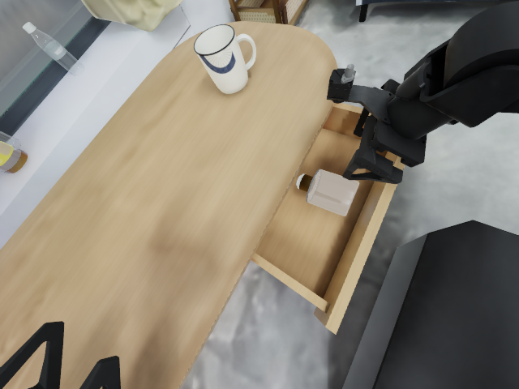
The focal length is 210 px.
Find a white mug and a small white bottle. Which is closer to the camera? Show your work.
White mug: pixel (220, 43), depth ~ 41.9 cm
Small white bottle: pixel (337, 194), depth ~ 35.1 cm
Depths: 35.1 < 41.9
Answer: small white bottle
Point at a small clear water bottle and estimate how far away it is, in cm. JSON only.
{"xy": [57, 51], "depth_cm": 74.2}
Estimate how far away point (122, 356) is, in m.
0.302
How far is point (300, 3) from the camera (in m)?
1.126
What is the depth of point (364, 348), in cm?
50.4
